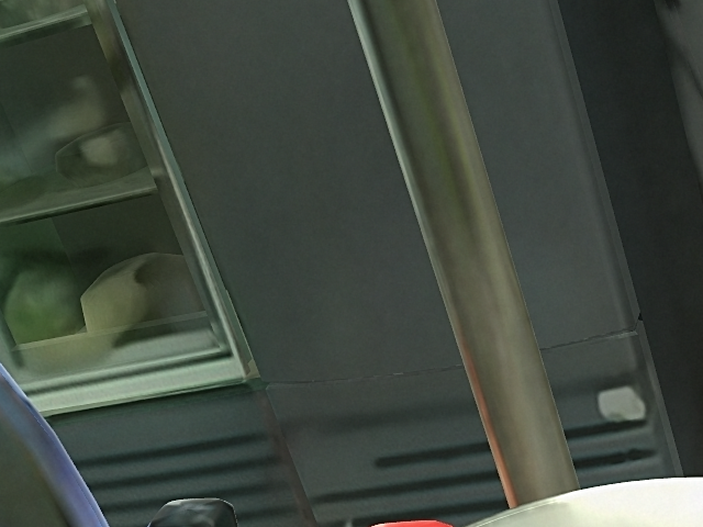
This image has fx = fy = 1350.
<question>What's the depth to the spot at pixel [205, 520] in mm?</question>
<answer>524mm</answer>
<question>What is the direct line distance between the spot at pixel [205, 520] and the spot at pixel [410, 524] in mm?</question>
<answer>80mm</answer>
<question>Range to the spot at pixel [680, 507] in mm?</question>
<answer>349mm</answer>
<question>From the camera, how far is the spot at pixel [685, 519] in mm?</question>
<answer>348mm</answer>
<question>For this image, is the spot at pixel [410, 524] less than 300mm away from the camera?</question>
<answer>no</answer>
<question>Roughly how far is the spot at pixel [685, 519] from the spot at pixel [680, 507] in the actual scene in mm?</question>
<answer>4mm</answer>
